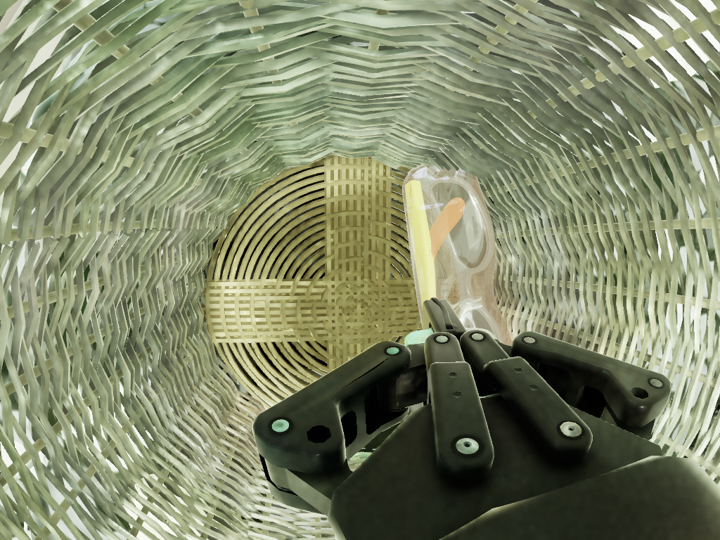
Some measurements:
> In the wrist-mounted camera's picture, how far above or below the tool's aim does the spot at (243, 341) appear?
3.4 centimeters down.
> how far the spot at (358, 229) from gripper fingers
Approx. 7.2 centimeters.
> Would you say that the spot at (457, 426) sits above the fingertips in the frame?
No.
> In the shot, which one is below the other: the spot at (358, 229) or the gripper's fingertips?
The gripper's fingertips.
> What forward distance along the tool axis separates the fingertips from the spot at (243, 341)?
Approx. 3.9 centimeters.
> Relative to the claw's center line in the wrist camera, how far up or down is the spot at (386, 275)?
0.4 centimeters up.
